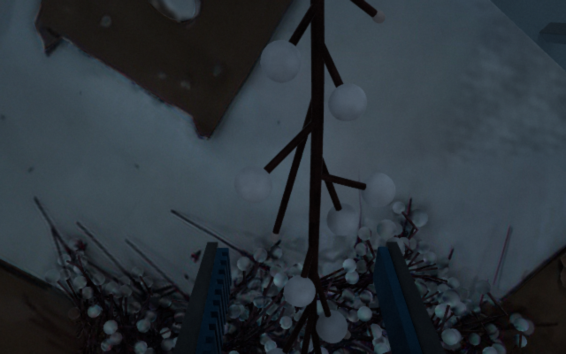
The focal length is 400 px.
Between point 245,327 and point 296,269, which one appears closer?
point 296,269

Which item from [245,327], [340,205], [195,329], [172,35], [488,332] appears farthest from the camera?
[488,332]

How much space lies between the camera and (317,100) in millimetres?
110

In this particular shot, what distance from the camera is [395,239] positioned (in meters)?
0.305

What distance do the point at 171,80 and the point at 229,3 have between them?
7.1 cm

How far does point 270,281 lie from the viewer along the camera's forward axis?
0.332 m

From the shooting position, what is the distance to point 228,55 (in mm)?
294

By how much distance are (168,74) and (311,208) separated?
0.219 metres

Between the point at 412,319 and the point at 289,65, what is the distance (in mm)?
74

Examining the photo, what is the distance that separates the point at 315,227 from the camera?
0.124 metres

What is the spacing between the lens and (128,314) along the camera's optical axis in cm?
36.6

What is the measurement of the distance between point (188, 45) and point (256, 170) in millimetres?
216

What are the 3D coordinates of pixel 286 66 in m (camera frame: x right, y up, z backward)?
(0.001, 0.026, -0.094)

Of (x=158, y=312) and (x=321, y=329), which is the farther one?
(x=158, y=312)

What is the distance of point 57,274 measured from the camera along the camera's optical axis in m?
0.351

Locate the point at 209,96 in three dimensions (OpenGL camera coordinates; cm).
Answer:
(-5.7, 6.2, -30.6)

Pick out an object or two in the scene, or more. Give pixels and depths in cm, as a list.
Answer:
- dark branch [278, 67]: 9.4 cm

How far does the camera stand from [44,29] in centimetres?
28.5
